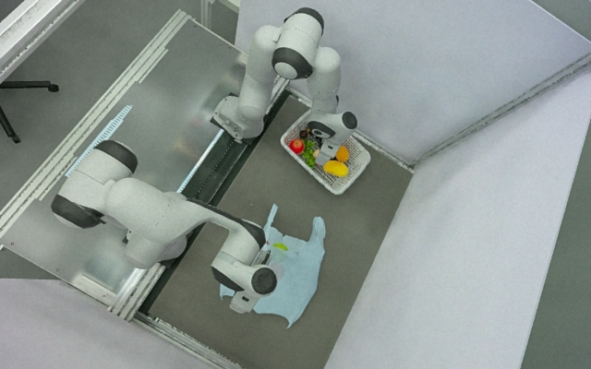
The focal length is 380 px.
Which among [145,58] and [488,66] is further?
[145,58]

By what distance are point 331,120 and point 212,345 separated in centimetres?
96.0

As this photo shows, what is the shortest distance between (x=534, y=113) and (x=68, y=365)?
1.360 m

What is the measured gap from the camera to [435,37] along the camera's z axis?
1208mm

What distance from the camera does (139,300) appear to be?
4.645 feet

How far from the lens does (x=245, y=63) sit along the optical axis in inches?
69.67

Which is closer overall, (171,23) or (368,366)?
(368,366)

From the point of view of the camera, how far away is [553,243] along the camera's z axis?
31.47 inches

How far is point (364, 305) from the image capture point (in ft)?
4.907

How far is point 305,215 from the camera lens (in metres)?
1.652

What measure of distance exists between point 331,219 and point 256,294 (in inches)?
30.21

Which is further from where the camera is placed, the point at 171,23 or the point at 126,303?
the point at 171,23

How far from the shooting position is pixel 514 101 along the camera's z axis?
4.032ft

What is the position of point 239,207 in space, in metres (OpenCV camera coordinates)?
(-0.236, 0.096, 1.594)

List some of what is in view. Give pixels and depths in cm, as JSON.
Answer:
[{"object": "white plastic basket", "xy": [365, 154], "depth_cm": 168.6}, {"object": "yellow fake mango", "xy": [337, 172], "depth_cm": 167.8}]

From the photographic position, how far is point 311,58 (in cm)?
105.5

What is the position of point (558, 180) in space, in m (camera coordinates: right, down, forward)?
(0.621, -0.010, 0.893)

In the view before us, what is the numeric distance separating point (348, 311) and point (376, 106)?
0.887m
